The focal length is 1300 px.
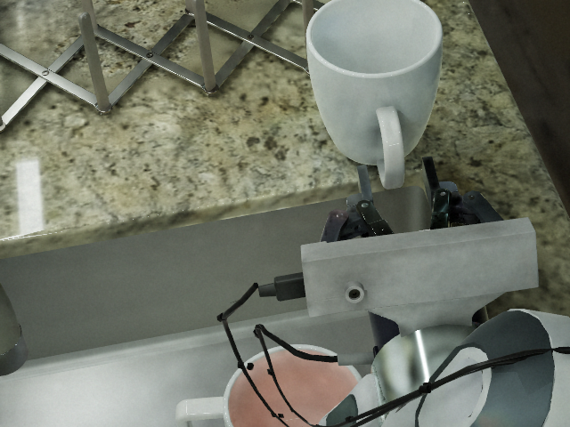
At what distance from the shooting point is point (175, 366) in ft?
3.44

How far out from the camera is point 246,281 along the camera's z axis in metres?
1.03

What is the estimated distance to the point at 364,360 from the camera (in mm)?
801

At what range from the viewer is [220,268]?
3.322ft

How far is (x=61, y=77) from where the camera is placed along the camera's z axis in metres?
1.05

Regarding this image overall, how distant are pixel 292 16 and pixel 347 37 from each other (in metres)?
0.15

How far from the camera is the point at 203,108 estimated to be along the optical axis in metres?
1.03

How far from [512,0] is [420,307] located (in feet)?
6.04

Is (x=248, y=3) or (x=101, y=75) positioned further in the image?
(x=248, y=3)

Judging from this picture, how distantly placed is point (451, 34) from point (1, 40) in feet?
1.25

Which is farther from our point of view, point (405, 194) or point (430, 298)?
point (405, 194)

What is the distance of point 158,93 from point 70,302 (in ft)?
0.59

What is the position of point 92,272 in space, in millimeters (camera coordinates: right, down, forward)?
(-147, 45, 990)

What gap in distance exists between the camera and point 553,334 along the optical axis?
2.096 ft

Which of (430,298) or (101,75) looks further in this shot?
(101,75)

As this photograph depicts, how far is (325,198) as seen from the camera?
0.97m

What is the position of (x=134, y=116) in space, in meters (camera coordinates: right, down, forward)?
(-0.119, -0.077, 1.029)
